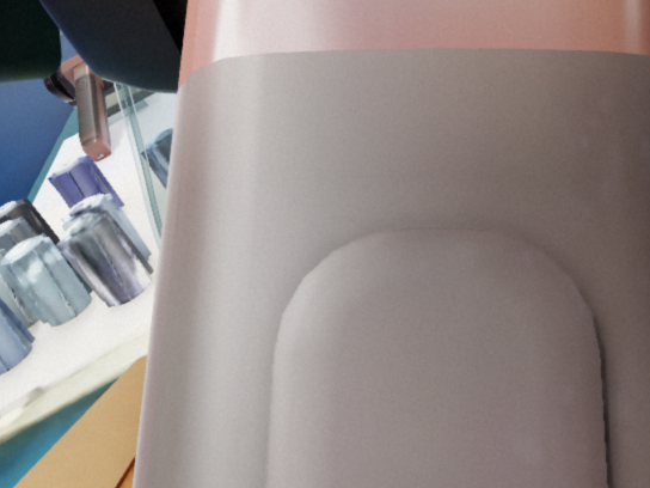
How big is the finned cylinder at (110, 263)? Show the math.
Actual size ≈ 7.6 cm
Endpoints: (76, 222), (137, 295)
Apparent size = √((137 − 76)² + (295 − 222)²) = 95 px
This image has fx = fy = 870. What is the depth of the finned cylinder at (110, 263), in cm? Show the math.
Depth = focal length × actual size ÷ apparent size = 870 × 7.6 ÷ 95 = 69.6 cm
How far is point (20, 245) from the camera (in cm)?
72.6
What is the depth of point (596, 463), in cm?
3.7
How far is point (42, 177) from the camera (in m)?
1.33
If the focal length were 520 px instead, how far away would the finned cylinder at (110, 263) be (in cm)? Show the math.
Depth = focal length × actual size ÷ apparent size = 520 × 7.6 ÷ 95 = 41.6 cm
